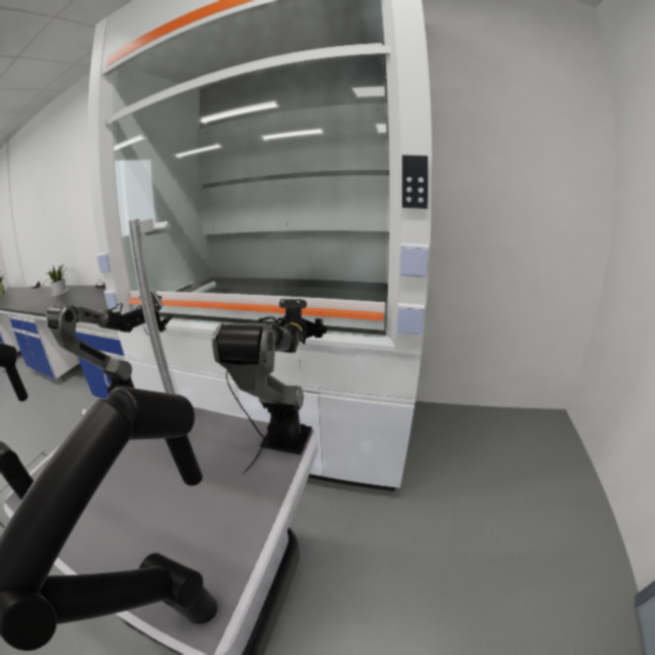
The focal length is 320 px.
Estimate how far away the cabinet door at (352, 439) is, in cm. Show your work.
Physical size ≈ 36.8 cm
Edge pixels: (321, 436), (407, 446)
Size in the image = √((407 - 321)² + (446 - 436)²) = 87 px
Depth = focal length · physical size / size in the image = 320 · 36.8 / 87 = 135.4 cm
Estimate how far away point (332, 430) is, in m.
1.301
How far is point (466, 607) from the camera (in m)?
0.831
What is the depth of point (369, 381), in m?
1.170
